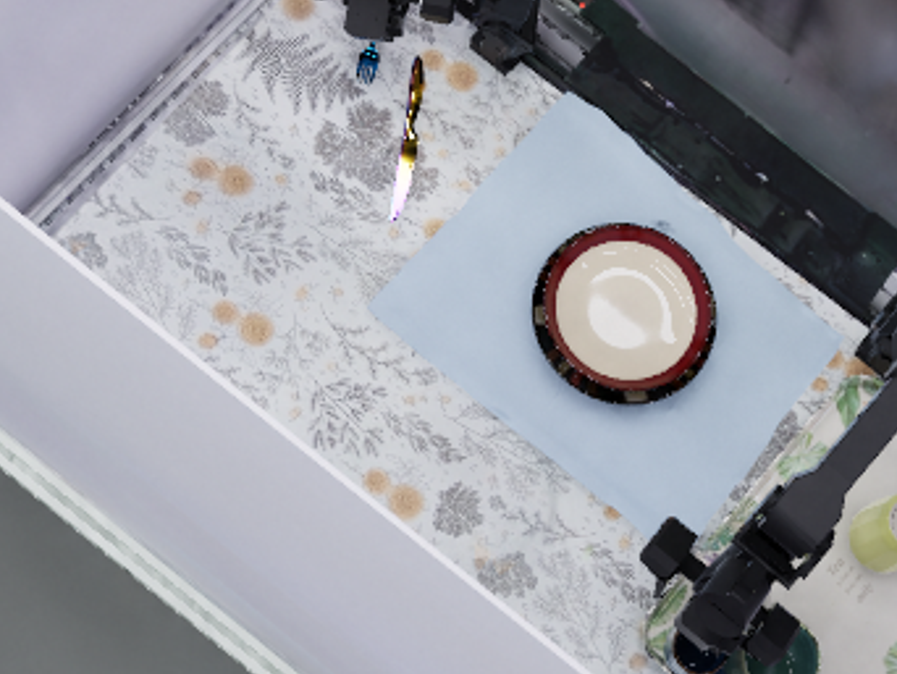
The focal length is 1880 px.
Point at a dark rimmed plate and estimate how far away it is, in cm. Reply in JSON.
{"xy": [625, 399], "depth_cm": 221.2}
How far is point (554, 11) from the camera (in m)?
2.382
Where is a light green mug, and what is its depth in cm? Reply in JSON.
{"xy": [882, 541], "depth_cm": 215.6}
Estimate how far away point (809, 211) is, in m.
2.375
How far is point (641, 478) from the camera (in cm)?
221.4
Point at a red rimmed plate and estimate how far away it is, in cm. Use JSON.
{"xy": [649, 313], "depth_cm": 225.8}
